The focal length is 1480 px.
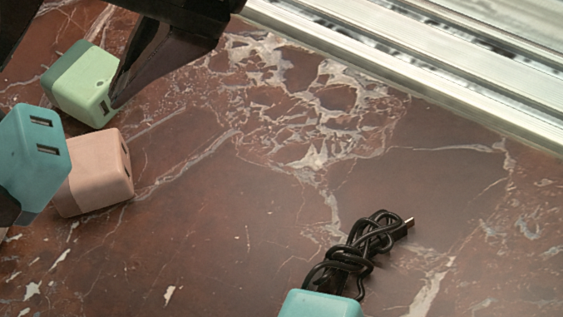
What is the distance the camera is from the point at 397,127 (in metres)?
0.847

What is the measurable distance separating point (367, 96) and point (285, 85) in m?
0.052

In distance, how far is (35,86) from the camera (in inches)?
36.77

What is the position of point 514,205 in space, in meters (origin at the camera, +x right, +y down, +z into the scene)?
(0.125, 0.025, 0.798)

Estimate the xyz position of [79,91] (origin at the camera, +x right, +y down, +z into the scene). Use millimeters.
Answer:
(-122, -40, 885)

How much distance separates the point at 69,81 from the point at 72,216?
0.086 meters

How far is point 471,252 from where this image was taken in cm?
78.6

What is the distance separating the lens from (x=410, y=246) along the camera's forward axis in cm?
79.7

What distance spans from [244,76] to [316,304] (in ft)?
0.632

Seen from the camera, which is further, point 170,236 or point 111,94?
point 170,236

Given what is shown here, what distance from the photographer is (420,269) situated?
78.7 cm

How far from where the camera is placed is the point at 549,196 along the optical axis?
0.796 m

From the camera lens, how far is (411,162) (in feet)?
2.725

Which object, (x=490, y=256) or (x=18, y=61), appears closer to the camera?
(x=490, y=256)

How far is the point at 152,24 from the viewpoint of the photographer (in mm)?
671

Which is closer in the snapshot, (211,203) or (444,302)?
(444,302)

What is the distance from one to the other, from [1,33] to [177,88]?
0.278 metres

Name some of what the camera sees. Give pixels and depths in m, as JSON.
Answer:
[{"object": "bundled black cable", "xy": [324, 270], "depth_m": 0.776}, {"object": "blue plug", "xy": [9, 152], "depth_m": 0.692}]
